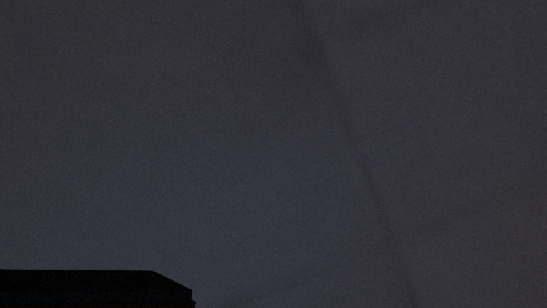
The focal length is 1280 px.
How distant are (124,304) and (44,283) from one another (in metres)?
0.02

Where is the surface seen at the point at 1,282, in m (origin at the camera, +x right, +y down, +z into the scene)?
(-0.065, 0.031, 0.307)

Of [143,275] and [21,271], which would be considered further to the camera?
[143,275]

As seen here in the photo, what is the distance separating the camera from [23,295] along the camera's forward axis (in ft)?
1.00

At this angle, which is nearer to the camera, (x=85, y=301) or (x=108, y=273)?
(x=85, y=301)

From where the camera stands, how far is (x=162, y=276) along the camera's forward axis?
13.63 inches

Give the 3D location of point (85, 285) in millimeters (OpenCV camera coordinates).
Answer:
(-47, 33, 320)

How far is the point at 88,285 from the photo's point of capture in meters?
0.32

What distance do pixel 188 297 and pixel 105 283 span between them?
0.92 inches

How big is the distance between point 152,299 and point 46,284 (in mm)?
29

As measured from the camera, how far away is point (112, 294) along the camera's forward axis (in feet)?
1.05

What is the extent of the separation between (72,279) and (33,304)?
0.065ft

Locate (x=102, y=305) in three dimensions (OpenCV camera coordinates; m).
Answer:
(-0.043, 0.038, 0.319)

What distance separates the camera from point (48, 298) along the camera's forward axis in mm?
309

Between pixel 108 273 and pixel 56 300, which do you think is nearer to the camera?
pixel 56 300

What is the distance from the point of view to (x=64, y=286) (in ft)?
1.04

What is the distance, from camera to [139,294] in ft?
1.07

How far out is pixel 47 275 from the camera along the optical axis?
0.32 meters

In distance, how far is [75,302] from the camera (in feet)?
1.03
